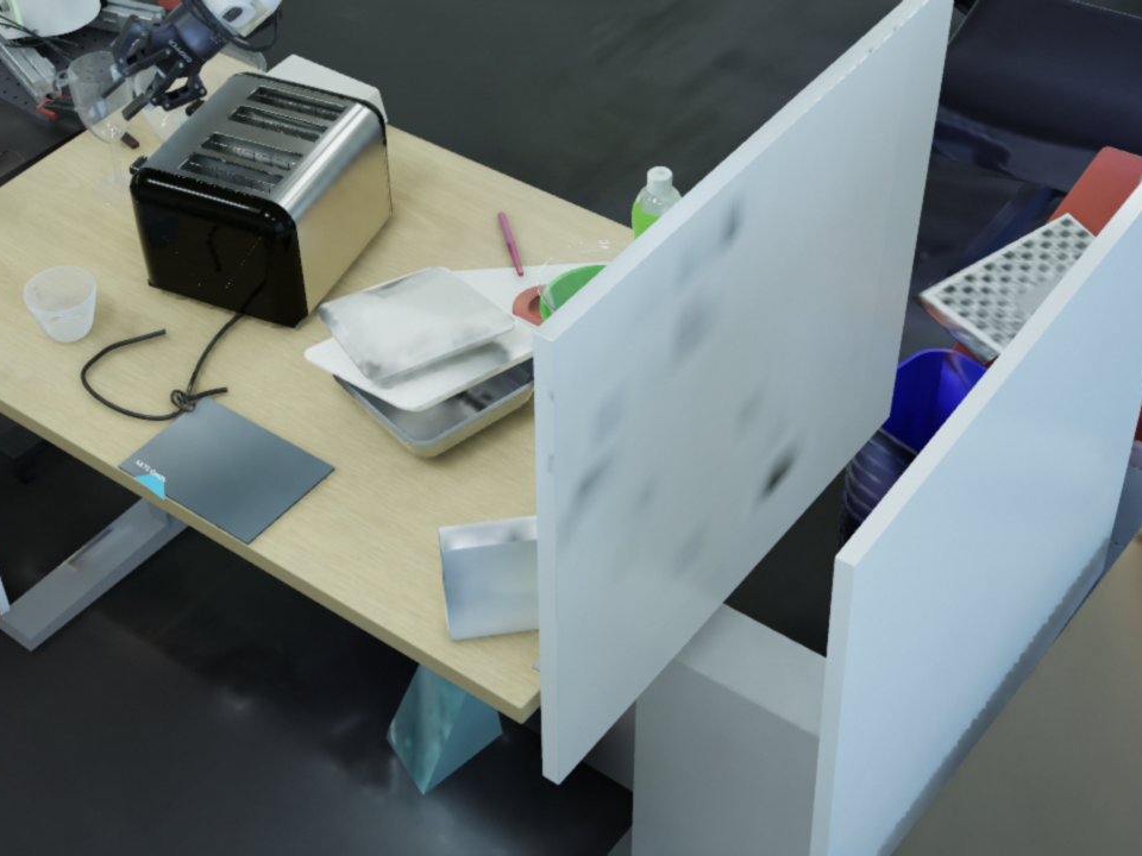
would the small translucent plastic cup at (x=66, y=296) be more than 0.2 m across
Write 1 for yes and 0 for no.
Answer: 0
